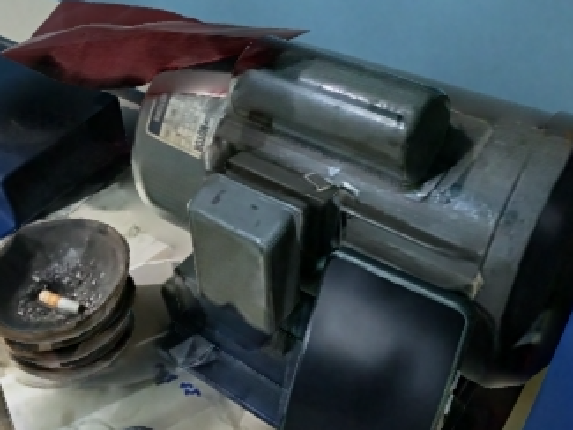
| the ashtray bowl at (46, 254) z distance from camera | 0.51 m. |
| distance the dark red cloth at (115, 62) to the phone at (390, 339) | 0.27 m. |
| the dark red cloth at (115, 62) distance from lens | 0.49 m. |
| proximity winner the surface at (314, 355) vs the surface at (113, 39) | The surface at (314, 355). |
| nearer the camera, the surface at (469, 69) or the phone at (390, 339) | The phone at (390, 339). |
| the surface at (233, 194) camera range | 0.40 m. |
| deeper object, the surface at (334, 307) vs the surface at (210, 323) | The surface at (210, 323). |
